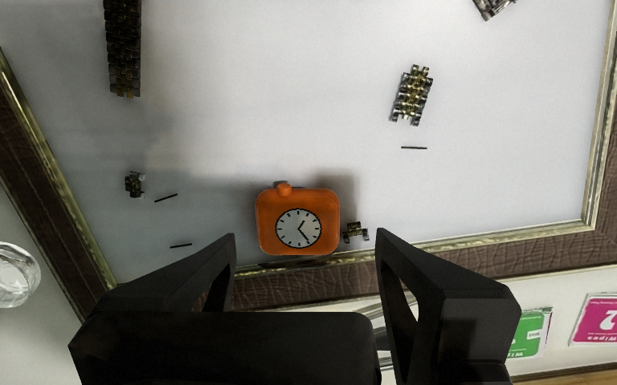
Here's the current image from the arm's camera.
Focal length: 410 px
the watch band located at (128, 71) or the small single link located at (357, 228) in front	the watch band
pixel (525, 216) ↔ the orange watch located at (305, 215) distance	0.112 meters
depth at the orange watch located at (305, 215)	0.192 meters
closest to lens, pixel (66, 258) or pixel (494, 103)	pixel (494, 103)
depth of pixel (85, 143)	0.189 meters
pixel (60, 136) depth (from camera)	0.188 meters
